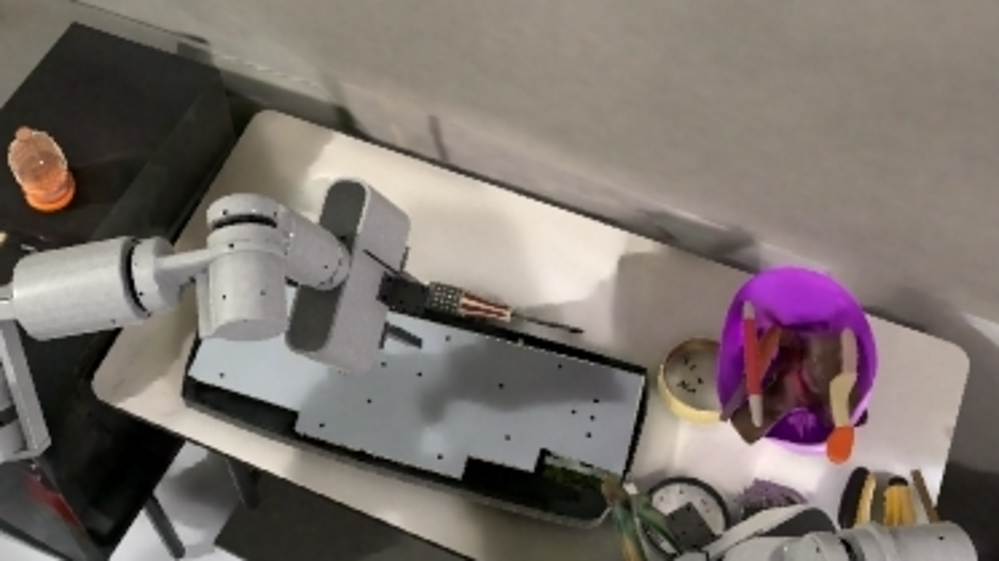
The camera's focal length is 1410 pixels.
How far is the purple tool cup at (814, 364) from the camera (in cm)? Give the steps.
Actual span ~ 14.9 cm
Edges: (719, 344), (874, 377)
Span in the image = sqrt((874 - 719)**2 + (377 - 344)**2) = 158 px
Distance = focal length * actual span / span in the image = 1410 * 14.9 / 158 = 133.0 cm
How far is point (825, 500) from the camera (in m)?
1.364
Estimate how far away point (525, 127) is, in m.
1.482
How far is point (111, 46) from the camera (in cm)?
153.5
